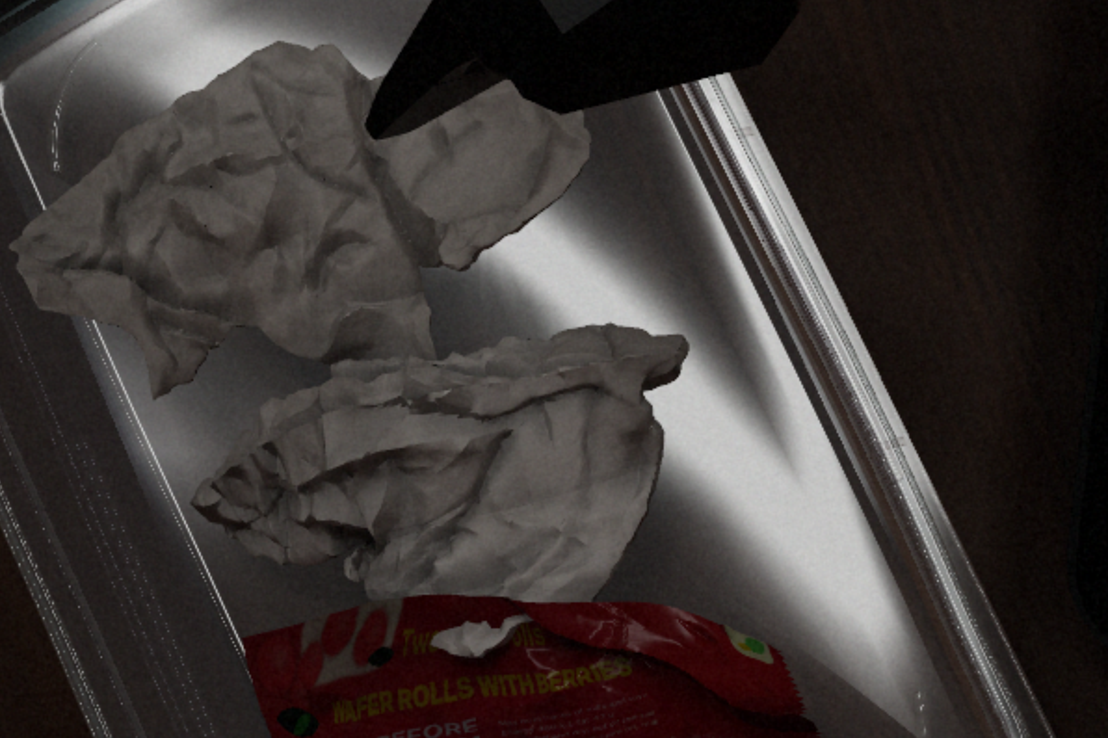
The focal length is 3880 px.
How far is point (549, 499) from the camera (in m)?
0.924
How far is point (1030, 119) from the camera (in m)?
0.951
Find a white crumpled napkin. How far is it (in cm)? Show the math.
Position in the image: (478, 463)
Edges: (226, 457), (661, 463)
Size in pixels = sqrt((661 - 226)**2 + (463 - 457)**2) = 435 px
Physical size ~ 10.4 cm
Depth = focal length * physical size / size in pixels = 3880 * 10.4 / 435 = 92.8 cm
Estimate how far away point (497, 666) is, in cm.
91.3
